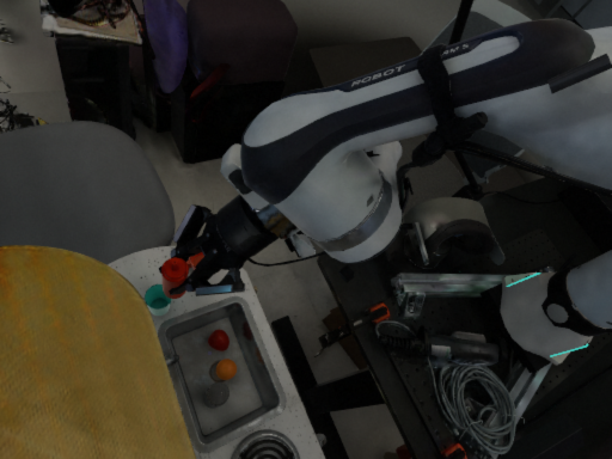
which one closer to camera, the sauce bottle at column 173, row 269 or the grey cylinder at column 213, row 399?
The sauce bottle.
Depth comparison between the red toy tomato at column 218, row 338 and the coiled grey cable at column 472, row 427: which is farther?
The red toy tomato.
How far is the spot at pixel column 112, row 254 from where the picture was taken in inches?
33.7 inches.
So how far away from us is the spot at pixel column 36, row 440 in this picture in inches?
11.1 inches.
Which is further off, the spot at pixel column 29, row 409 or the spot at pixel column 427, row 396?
The spot at pixel column 427, row 396.
